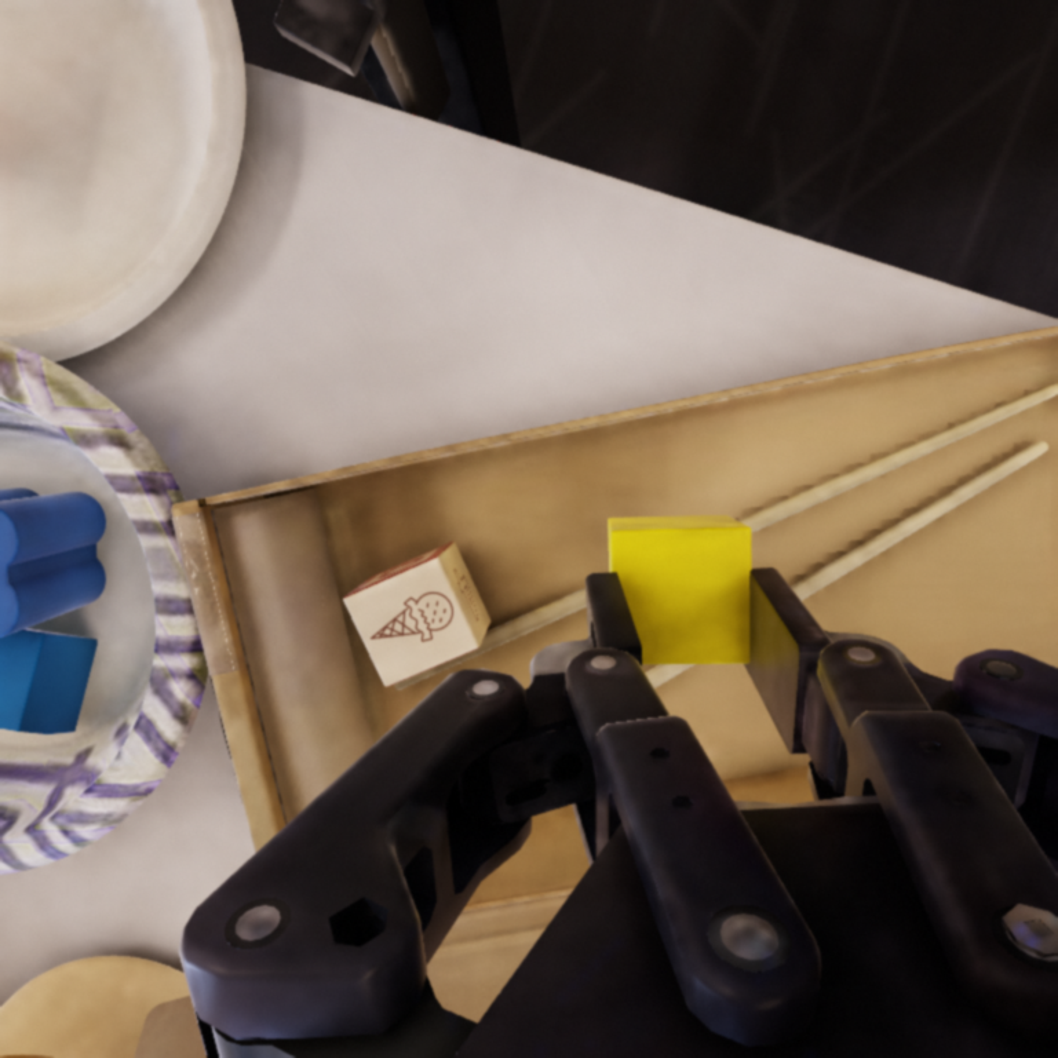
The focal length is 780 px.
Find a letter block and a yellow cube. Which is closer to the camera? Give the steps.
Letter block: pixel (430, 610), depth ≈ 20.5 cm
Yellow cube: pixel (679, 582), depth ≈ 16.3 cm
Comparison: 16.3 < 20.5
Closer to the camera: yellow cube
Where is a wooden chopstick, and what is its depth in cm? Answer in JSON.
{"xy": [965, 491], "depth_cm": 22.2}
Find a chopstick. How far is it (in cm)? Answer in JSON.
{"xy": [919, 449], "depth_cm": 22.2}
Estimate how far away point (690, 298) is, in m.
0.226
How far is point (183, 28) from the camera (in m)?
0.215
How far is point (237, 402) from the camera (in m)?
0.236
